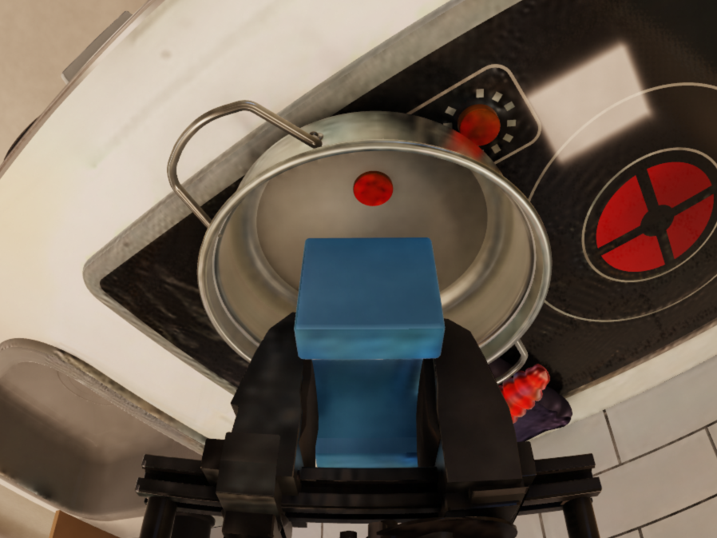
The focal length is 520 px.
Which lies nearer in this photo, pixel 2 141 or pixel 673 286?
pixel 673 286

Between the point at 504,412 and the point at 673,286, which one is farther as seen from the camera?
the point at 673,286

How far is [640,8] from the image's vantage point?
0.381 feet

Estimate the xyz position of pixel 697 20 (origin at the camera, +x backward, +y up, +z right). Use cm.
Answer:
(-11.7, 7.0, 9.8)

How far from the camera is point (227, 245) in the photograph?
0.514 feet

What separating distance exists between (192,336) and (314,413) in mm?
101

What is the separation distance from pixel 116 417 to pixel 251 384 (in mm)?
345

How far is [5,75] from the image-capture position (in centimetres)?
78.4

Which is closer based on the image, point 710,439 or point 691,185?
point 691,185

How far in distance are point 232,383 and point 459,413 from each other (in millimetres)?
148

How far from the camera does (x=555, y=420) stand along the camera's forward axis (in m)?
0.23

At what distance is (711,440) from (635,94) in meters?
0.19

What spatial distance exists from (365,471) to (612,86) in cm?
12.2

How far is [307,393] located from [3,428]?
39.8 cm

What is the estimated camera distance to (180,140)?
115mm

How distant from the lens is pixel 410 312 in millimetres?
102

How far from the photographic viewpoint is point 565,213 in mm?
165

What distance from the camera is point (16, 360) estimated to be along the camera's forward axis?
0.22m

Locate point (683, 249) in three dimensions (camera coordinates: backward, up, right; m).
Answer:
(-0.177, 0.006, 0.126)

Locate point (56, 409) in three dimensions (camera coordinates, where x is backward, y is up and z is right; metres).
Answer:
(-0.390, -0.126, -0.259)

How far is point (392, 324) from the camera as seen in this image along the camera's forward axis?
0.327 ft

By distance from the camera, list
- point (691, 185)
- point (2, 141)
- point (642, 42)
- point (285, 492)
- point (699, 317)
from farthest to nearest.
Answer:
point (2, 141) > point (699, 317) > point (691, 185) > point (642, 42) > point (285, 492)

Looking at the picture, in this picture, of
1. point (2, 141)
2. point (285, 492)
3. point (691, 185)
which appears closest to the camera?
point (285, 492)
